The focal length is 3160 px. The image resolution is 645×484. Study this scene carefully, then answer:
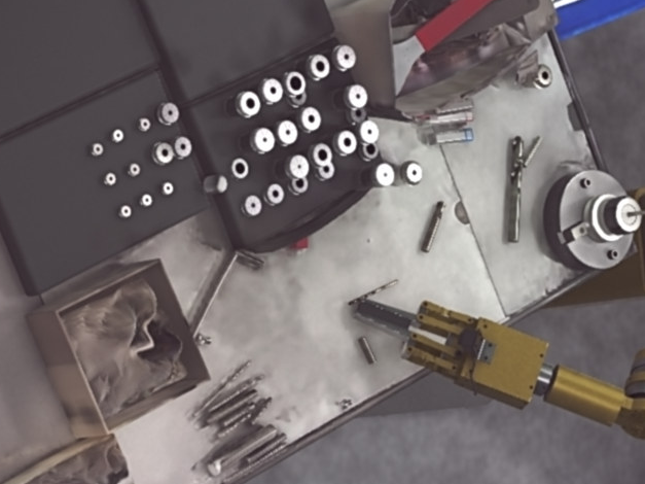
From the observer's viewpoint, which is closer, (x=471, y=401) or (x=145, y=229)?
(x=145, y=229)

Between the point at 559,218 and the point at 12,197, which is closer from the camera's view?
the point at 12,197

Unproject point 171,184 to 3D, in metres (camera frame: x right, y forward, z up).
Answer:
(-0.179, 3.747, 0.068)

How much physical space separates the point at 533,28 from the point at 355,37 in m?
0.284

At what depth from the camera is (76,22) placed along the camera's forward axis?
3707 millimetres

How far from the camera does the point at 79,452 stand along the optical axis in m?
3.617

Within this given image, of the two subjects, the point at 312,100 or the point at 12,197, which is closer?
the point at 12,197

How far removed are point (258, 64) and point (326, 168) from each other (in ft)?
0.513

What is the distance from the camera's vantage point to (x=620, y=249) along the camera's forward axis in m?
4.173

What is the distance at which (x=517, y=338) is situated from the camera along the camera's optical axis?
3.939 metres

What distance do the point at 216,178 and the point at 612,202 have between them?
23.57 inches

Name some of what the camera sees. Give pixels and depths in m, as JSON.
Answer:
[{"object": "collet case", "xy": [60, 219], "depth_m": 3.661}, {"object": "red handled spanner wrench", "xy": [469, 0], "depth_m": 4.027}, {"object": "cardboard box", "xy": [144, 351], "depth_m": 3.683}, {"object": "black collet tray", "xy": [263, 3], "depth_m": 3.856}, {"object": "tool holder tightening fixture", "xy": [563, 210], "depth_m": 4.119}]

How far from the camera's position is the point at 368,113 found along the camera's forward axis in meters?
3.953

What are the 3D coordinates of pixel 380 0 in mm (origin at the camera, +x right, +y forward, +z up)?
(71, 3895, 297)

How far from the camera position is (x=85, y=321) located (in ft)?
11.949

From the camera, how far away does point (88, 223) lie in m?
3.684

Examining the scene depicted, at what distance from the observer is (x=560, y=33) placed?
4.619 m

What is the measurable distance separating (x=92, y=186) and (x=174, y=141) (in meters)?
0.125
